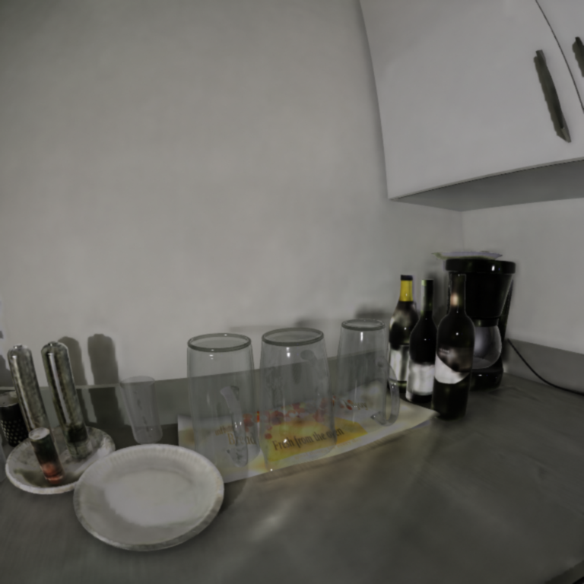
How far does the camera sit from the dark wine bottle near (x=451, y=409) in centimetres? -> Around 53.2 centimetres.
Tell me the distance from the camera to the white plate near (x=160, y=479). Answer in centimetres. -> Around 38.5 centimetres.
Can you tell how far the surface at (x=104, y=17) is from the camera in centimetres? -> Around 43.2 centimetres.
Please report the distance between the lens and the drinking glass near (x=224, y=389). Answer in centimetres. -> Around 42.2 centimetres.
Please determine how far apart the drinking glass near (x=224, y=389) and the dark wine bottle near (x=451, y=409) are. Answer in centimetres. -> Around 45.3 centimetres.
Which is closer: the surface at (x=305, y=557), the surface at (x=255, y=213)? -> The surface at (x=305, y=557).
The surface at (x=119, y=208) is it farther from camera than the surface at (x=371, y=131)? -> Nope.
